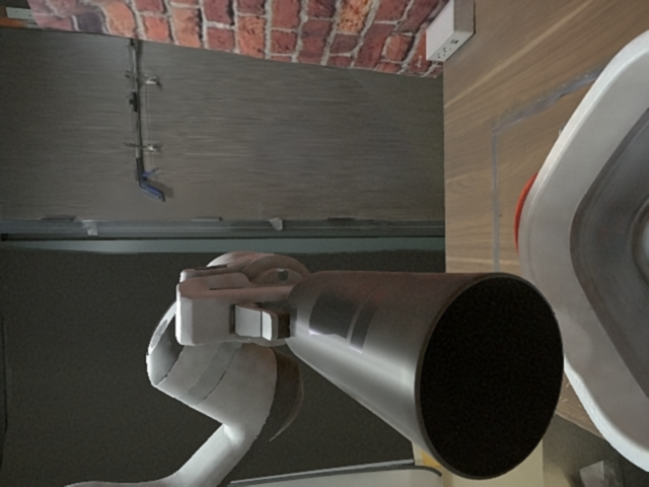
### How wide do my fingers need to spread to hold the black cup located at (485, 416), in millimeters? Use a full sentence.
Edge to edge, the black cup located at (485, 416) spans 84mm.

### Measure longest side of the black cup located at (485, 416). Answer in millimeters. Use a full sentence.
In real life, the black cup located at (485, 416) is about 132mm long.

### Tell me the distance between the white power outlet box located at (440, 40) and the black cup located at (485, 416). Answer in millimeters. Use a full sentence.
distance from the white power outlet box located at (440, 40) to the black cup located at (485, 416) is roughly 884mm

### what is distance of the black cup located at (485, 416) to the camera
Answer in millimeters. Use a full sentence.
In camera coordinates, the black cup located at (485, 416) has a depth of 241mm.

